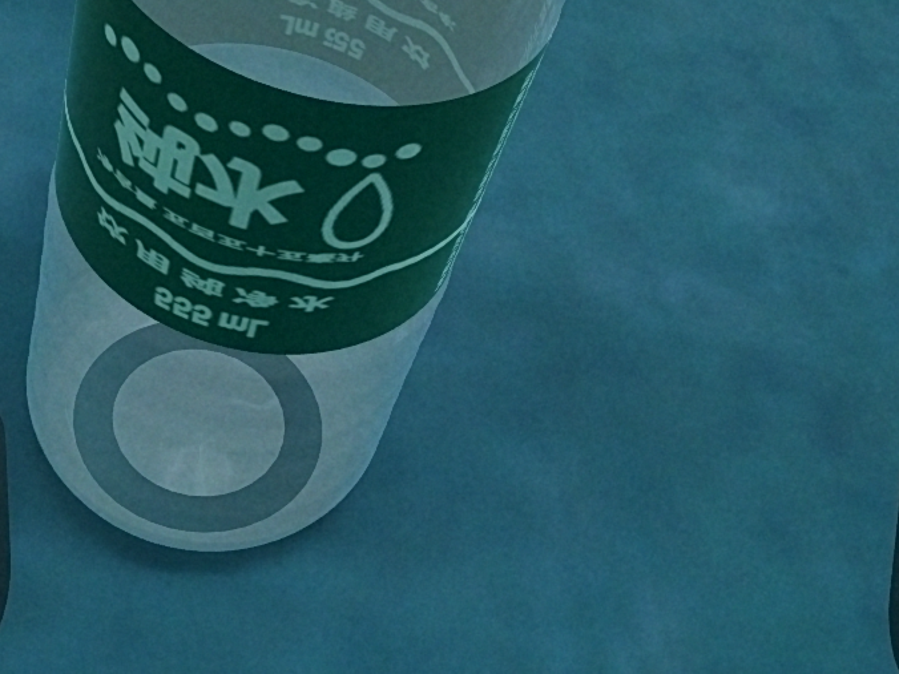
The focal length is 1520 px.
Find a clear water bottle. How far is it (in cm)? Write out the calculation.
Position in the image: (325, 154)
Opposite edges: (69, 56), (518, 113)
Size in the image = sqrt((518 - 69)^2 + (113 - 56)^2) = 453 px
Real size: about 5.9 cm
Depth = focal length * real size / size in the image = 1520 * 5.9 / 453 = 19.8 cm
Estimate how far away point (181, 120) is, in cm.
18.5
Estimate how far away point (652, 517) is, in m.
0.293
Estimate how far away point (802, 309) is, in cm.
34.2
